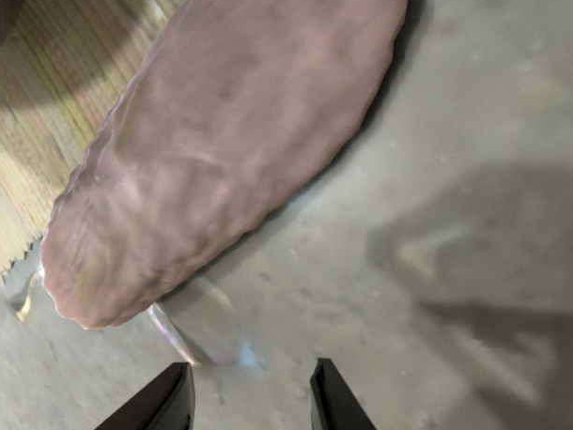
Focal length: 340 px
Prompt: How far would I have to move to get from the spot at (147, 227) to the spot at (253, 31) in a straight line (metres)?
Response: Best guess: 0.087 metres.

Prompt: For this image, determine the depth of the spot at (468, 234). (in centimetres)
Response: The depth is 13.2 centimetres.

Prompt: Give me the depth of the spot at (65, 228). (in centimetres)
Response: 15.5 centimetres.

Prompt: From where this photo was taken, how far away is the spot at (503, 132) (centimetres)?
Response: It's 11.8 centimetres away.

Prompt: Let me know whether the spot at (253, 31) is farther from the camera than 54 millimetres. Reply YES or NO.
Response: YES

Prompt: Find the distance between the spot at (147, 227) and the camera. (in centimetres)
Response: Close to 14.4 centimetres.

